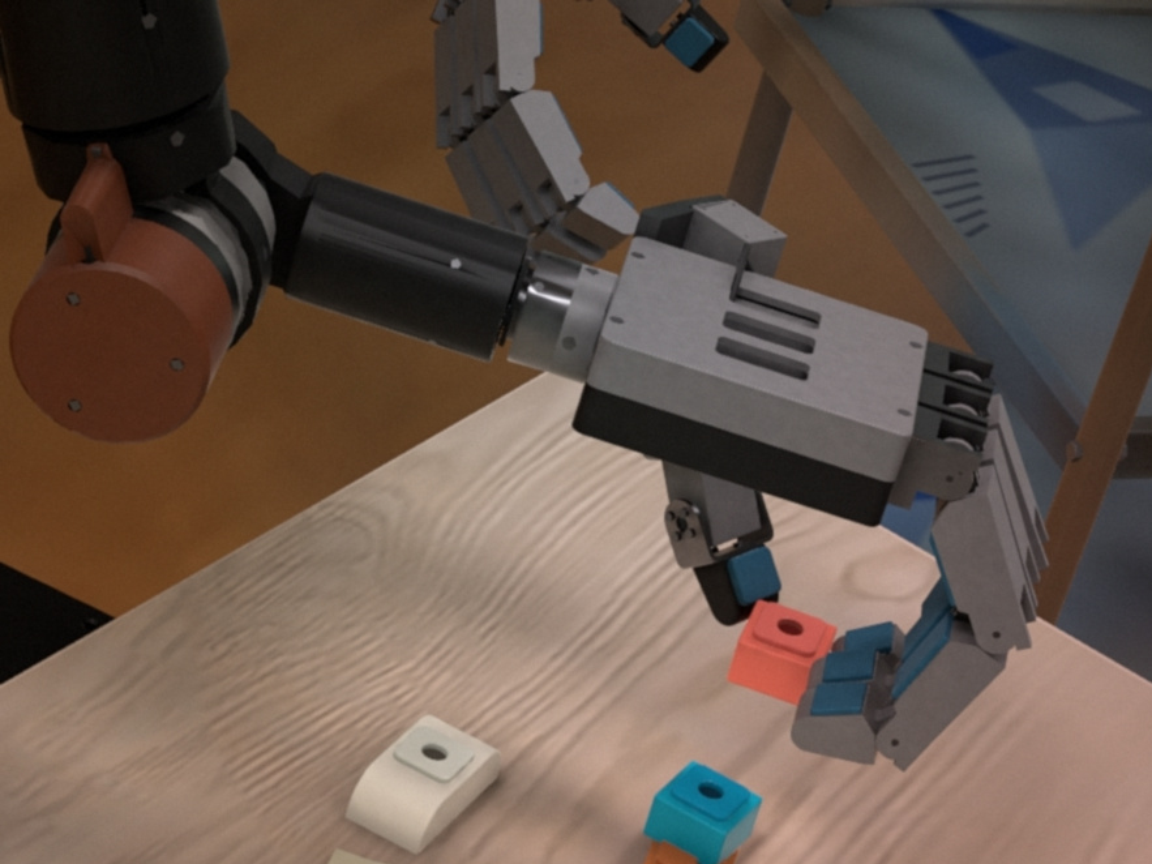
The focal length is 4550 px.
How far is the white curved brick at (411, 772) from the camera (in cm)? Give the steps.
Actual size ≈ 3.6 cm
Edge pixels: (387, 748), (455, 816)
Size in pixels = √((455 - 387)² + (816 - 748)²) = 96 px
Depth = focal length × actual size / size in pixels = 4550 × 3.6 / 96 = 170.6 cm
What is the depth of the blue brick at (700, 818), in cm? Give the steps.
Actual size ≈ 3.4 cm
Edge pixels: (683, 850), (724, 775)
Size in pixels = √((724 - 683)² + (850 - 775)²) = 85 px
Depth = focal length × actual size / size in pixels = 4550 × 3.4 / 85 = 182.0 cm
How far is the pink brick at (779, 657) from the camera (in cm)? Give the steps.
Actual size ≈ 3.4 cm
Edge pixels: (767, 694), (796, 611)
Size in pixels = √((796 - 767)² + (694 - 611)²) = 88 px
Depth = focal length × actual size / size in pixels = 4550 × 3.4 / 88 = 175.8 cm
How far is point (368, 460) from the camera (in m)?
3.278
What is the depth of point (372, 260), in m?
1.591
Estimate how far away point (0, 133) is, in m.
3.529
